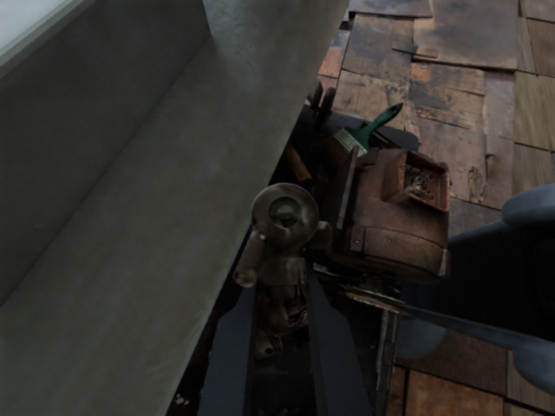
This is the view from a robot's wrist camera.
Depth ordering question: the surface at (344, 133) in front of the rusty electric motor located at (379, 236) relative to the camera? No.
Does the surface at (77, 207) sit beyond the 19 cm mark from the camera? No.
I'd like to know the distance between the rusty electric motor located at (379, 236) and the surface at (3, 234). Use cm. ~30.9 cm.
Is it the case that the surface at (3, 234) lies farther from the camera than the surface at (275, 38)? No.
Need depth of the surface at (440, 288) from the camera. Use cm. ~43.1 cm.
